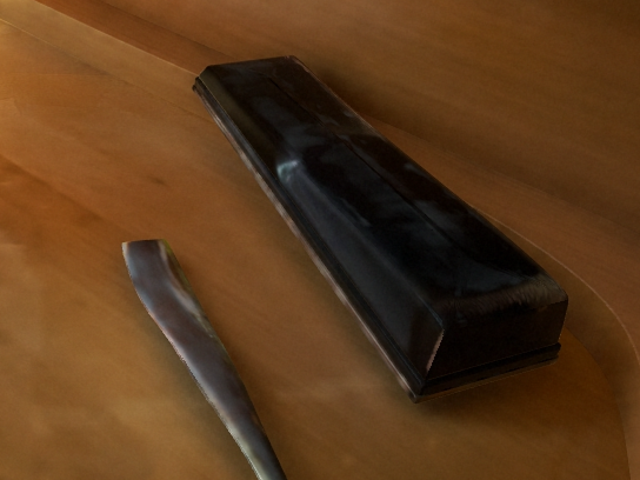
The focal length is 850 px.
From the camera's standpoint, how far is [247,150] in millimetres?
319

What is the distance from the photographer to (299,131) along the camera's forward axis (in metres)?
0.310

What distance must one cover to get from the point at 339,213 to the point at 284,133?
0.055m

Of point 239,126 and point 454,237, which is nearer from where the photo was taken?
point 454,237

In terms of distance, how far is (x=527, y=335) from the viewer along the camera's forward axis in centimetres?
23.9

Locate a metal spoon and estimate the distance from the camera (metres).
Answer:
(230,404), 0.202 metres

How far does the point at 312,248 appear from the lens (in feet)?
0.916

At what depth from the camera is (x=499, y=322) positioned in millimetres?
231

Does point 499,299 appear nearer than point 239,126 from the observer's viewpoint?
Yes

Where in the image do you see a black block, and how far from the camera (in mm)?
[382,268], 246 mm

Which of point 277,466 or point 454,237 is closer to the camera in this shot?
point 277,466

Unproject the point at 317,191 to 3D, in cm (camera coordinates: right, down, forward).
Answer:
(-0.1, -1.6, 27.9)

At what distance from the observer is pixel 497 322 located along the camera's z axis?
9.06 inches

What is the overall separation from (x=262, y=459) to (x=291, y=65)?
0.696ft

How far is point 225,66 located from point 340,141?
0.264 ft

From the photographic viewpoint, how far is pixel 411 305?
0.235 m

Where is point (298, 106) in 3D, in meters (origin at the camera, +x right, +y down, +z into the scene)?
(-0.008, -0.052, 0.327)

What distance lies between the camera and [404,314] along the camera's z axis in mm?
237
